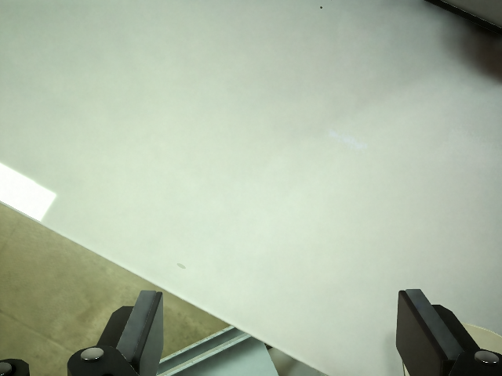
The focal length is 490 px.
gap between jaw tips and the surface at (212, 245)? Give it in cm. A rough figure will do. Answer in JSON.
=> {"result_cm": 15}
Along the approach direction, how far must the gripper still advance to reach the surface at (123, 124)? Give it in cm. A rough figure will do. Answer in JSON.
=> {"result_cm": 17}
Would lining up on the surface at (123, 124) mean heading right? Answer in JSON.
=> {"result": false}
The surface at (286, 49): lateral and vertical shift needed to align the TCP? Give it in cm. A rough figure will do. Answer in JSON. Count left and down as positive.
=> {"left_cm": -2, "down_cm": -9}
